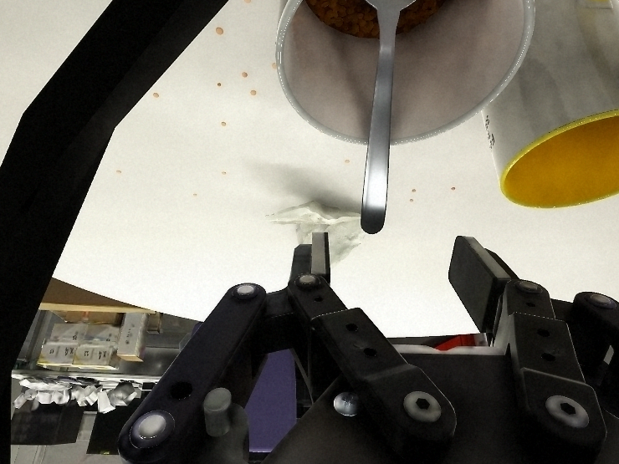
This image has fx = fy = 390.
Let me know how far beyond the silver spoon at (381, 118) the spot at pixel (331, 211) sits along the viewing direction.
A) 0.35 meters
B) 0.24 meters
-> B
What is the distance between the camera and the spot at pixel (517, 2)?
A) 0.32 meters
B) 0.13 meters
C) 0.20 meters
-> B
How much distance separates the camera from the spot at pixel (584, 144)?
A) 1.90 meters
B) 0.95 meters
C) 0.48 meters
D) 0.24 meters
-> D
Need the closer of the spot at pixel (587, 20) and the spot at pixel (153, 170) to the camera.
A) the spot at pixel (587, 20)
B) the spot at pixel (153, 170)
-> A
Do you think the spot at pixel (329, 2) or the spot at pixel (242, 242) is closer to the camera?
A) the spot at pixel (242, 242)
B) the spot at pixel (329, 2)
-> B
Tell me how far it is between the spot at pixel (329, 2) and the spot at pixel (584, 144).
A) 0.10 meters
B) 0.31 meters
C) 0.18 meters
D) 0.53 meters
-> C
